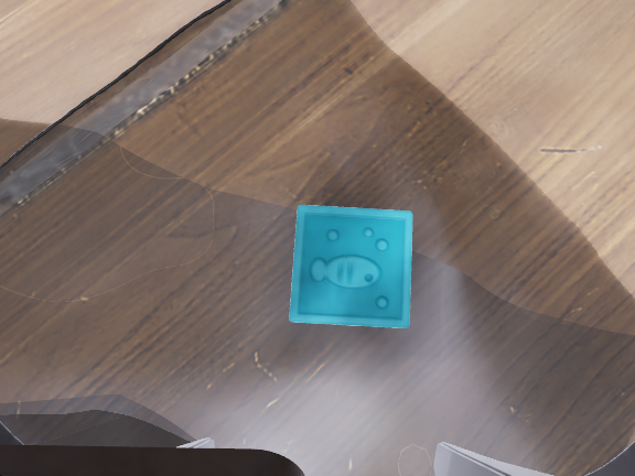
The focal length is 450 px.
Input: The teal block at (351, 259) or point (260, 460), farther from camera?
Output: the teal block at (351, 259)
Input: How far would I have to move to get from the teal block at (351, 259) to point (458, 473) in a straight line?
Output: roughly 10.0 cm
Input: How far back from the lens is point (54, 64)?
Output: roughly 28.9 cm
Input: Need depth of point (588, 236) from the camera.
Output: roughly 25.9 cm
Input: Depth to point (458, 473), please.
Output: roughly 12.5 cm
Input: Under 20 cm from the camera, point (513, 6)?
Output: no
